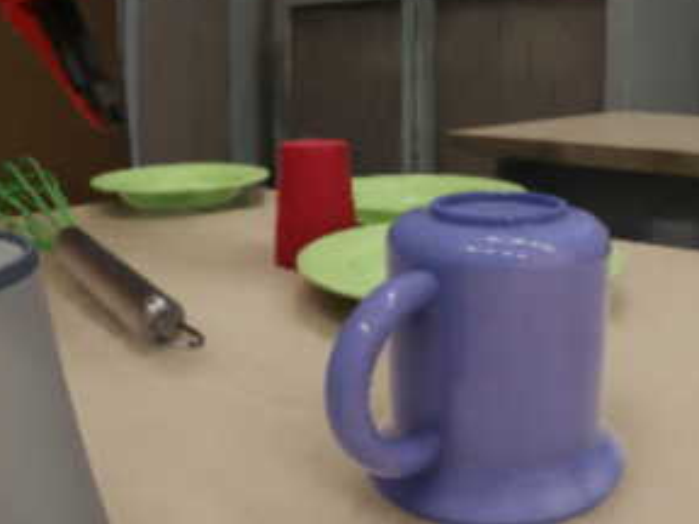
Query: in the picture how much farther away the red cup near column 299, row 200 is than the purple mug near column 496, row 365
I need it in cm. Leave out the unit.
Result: 19
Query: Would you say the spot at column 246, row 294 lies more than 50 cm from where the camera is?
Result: No.
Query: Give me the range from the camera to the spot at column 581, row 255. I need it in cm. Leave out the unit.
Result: 13
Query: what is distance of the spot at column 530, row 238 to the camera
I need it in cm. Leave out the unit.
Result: 13
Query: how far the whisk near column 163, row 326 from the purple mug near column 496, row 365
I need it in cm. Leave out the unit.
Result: 13
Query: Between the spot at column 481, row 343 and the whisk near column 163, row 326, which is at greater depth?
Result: whisk near column 163, row 326
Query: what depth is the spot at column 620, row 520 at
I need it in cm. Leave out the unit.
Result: 14
